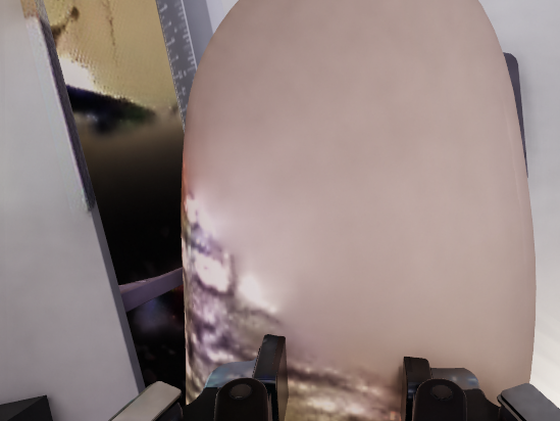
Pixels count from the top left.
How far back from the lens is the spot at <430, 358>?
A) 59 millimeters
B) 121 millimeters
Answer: B
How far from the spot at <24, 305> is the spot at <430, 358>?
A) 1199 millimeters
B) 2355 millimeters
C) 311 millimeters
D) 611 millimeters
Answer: D
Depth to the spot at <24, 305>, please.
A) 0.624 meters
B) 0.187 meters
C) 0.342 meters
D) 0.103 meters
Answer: A
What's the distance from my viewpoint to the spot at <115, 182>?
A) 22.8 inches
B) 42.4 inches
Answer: B
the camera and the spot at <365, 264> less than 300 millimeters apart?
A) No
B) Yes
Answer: B
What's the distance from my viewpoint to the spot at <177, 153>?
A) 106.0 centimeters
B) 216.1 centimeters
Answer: A
